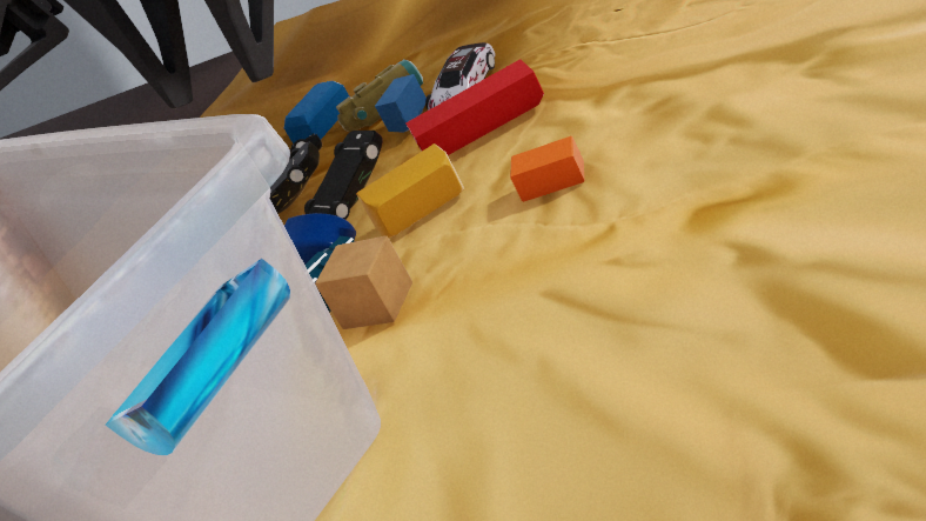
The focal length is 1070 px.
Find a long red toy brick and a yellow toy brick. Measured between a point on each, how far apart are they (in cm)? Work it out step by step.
Long red toy brick: at (475, 106), depth ≈ 60.2 cm
Yellow toy brick: at (414, 184), depth ≈ 55.7 cm
Difference in the image plane ≈ 5.8 cm
Depth difference = 60.2 - 55.7 = 4.5 cm
Distance = √(difference in the image plane² + depth difference²) = √(5.8² + 4.5²) = 7.3 cm
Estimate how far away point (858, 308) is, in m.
0.370
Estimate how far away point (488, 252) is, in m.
0.513
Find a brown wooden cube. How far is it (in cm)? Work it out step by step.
Location: (377, 296)
Edge pixels: (342, 244), (386, 323)
Span in pixels = √((386 - 342)² + (323 - 244)²) = 90 px
Physical span ≈ 4.5 cm
Depth = focal length · physical span / span in pixels = 1070 · 4.5 / 90 = 53.5 cm
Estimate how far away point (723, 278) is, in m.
0.417
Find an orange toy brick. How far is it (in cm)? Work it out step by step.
Location: (566, 166)
Edge pixels: (511, 181), (582, 157)
Span in pixels = √((582 - 511)² + (181 - 157)²) = 75 px
Physical span ≈ 3.7 cm
Depth = focal length · physical span / span in pixels = 1070 · 3.7 / 75 = 52.8 cm
